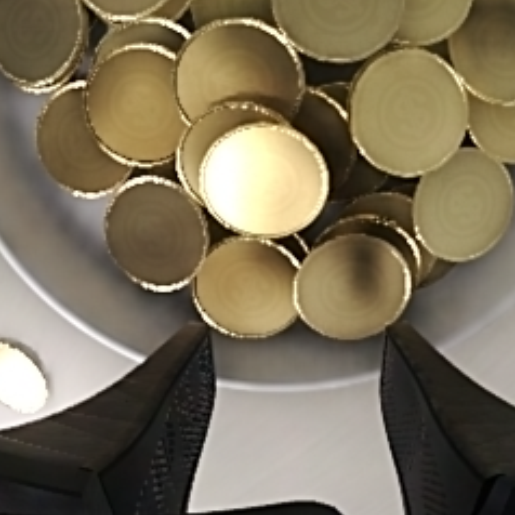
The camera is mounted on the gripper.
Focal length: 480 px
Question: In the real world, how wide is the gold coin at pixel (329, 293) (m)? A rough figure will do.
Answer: 0.03

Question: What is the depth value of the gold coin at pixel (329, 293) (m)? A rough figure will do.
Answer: 0.13

